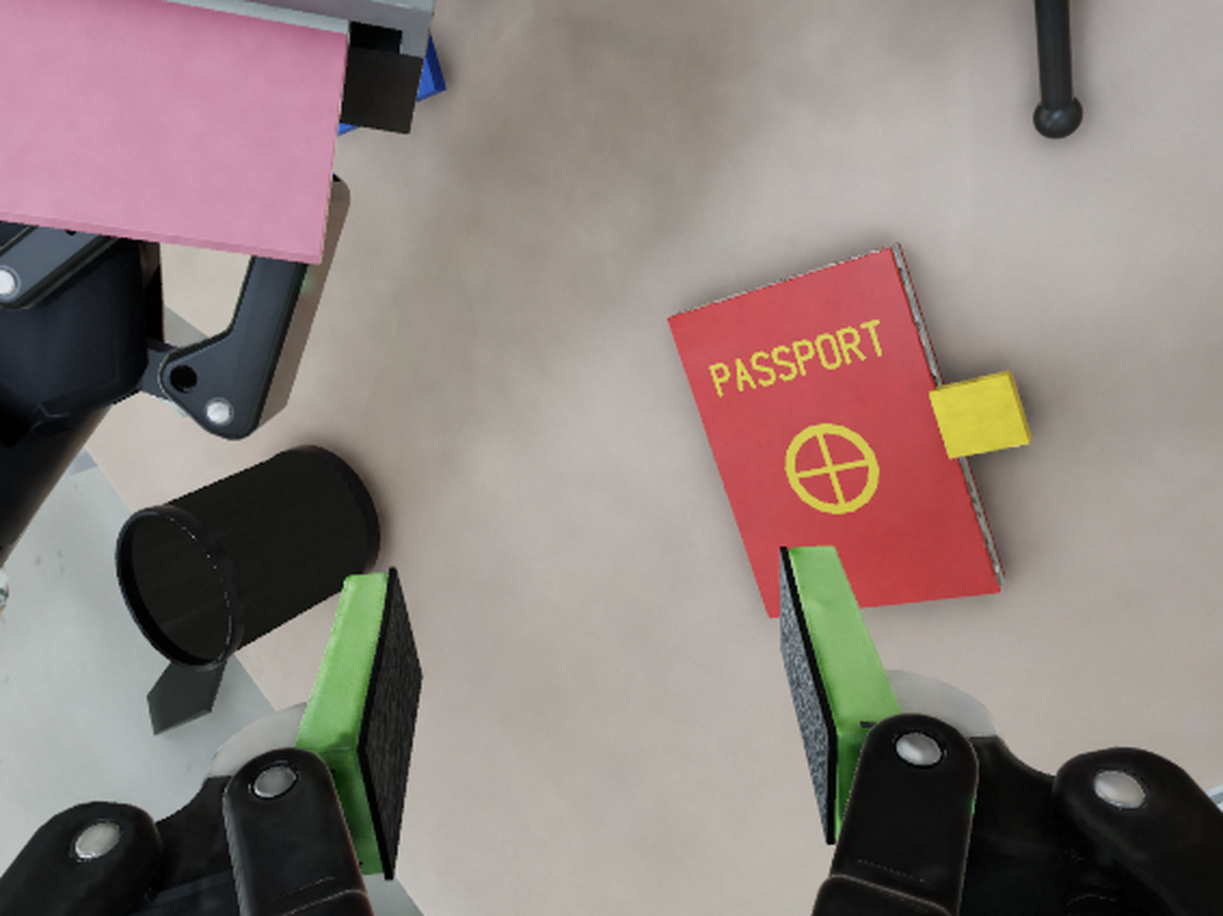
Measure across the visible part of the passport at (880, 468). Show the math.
Actual size ≈ 12.5 cm
Opposite edges: (814, 270), (924, 600)
Apparent size = √((924 - 814)² + (600 - 270)²) = 348 px
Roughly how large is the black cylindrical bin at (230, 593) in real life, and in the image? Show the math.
Actual size ≈ 12.5 cm
Opposite edges: (132, 616), (360, 477)
Apparent size = √((360 - 132)² + (616 - 477)²) = 267 px
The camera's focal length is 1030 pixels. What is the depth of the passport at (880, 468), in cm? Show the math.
Depth = focal length · actual size / apparent size = 1030 · 12.5 / 348 = 37.0 cm
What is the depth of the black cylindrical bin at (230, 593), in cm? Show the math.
Depth = focal length · actual size / apparent size = 1030 · 12.5 / 267 = 48.2 cm
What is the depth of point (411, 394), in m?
0.492
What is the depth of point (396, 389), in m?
0.496
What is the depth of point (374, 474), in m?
0.519
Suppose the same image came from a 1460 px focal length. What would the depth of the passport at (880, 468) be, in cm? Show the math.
Depth = focal length · actual size / apparent size = 1460 · 12.5 / 348 = 52.4 cm
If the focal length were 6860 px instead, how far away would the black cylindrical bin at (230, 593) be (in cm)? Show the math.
Depth = focal length · actual size / apparent size = 6860 · 12.5 / 267 = 321.2 cm
